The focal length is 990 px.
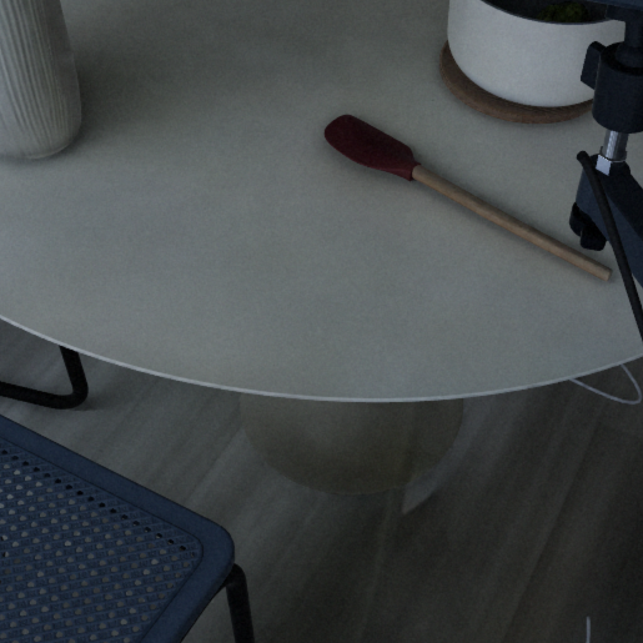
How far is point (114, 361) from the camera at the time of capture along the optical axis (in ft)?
2.648

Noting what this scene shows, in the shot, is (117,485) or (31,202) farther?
(117,485)

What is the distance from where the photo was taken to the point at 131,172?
0.957 meters

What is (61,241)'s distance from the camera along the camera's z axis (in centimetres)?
89.6

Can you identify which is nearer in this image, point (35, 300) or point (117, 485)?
point (35, 300)

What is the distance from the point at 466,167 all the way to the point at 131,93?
350 mm

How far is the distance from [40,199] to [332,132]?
10.90 inches

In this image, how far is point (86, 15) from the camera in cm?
113.1

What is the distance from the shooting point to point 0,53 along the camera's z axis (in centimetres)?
85.2

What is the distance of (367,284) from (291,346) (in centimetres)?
9.5

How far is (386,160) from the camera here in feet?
3.116

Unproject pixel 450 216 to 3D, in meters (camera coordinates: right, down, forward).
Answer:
(0.120, -0.098, 0.917)

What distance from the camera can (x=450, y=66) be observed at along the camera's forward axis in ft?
3.471

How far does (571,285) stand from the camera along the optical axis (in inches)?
33.78

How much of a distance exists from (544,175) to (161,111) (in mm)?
387

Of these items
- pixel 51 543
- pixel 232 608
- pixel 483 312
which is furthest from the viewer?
pixel 232 608

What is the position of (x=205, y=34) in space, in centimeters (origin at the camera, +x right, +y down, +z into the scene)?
(-12.5, -31.4, 111.1)
